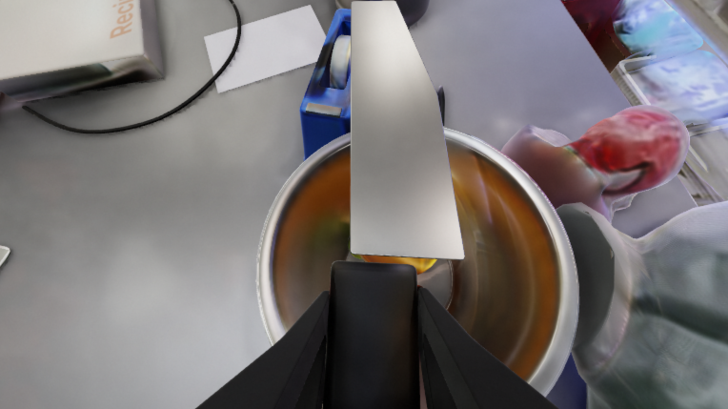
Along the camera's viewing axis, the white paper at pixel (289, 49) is 36.4 cm out.
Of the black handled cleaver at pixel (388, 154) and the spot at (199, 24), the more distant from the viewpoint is the spot at (199, 24).
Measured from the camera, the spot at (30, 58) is 31.9 cm away.
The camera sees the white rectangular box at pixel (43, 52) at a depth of 32.1 cm.
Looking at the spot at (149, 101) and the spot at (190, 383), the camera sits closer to the spot at (190, 383).
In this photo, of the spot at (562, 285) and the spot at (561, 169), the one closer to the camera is the spot at (562, 285).
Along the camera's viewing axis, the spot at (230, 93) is 34.4 cm out.
